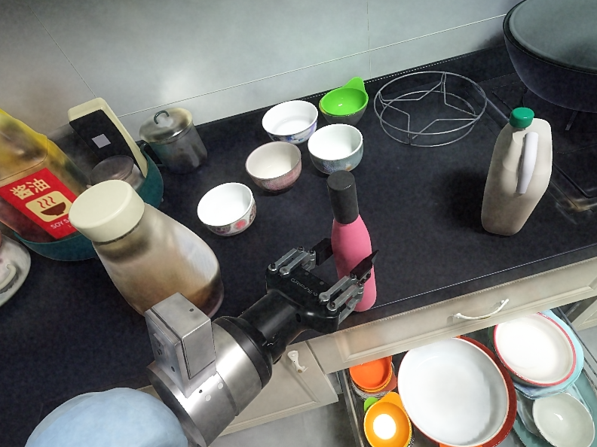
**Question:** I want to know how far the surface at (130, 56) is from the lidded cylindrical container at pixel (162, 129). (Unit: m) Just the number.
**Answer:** 0.150

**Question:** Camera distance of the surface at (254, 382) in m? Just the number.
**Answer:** 0.268

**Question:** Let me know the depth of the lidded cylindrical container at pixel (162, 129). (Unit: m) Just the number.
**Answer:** 0.729

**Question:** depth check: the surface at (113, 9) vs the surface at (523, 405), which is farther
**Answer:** surface at (523, 405)

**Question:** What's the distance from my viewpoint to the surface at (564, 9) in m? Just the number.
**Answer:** 0.555

